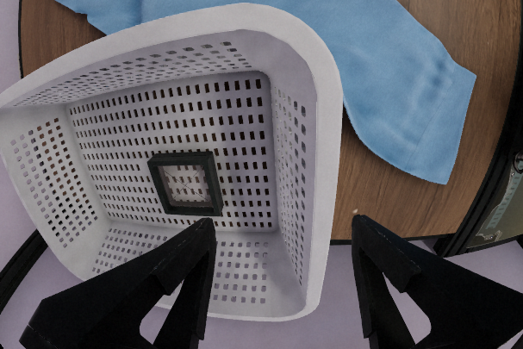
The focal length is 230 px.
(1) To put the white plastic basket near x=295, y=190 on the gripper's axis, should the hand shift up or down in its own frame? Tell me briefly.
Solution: Move down.
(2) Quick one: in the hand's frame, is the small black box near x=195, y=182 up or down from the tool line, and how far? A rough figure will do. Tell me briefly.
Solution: You'd move 2in down.
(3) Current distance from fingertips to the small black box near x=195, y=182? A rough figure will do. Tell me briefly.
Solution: 6in away.
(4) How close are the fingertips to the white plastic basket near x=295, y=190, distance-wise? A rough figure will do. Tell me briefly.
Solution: Around 3in to the white plastic basket.
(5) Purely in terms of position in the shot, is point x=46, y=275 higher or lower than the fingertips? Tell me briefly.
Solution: In the shot, point x=46, y=275 appears lower than the fingertips.
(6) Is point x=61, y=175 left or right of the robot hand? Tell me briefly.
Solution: left
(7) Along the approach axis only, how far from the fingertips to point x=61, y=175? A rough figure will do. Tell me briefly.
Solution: Looks like 4in.
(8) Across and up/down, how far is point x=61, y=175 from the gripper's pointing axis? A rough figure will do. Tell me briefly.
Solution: Shift 11in left and 2in down.
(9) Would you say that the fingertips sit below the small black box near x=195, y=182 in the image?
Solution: Yes.
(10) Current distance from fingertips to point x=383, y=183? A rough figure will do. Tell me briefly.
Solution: Distance is 7in.
